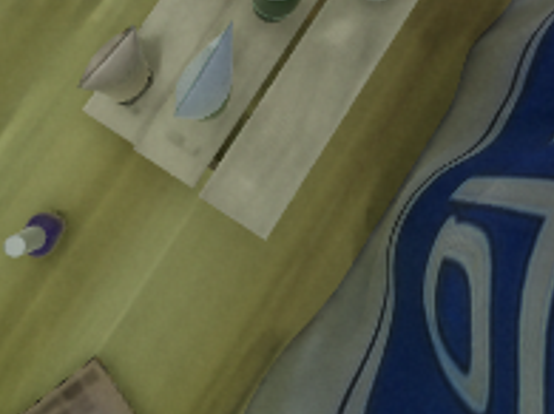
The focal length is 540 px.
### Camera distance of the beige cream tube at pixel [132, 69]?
about 30.1 cm

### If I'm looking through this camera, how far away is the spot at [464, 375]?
about 24.3 cm

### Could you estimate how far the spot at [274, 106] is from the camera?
about 33.0 cm

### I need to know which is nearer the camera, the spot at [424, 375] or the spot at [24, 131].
the spot at [424, 375]

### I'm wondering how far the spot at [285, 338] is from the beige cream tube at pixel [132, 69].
about 26.2 cm

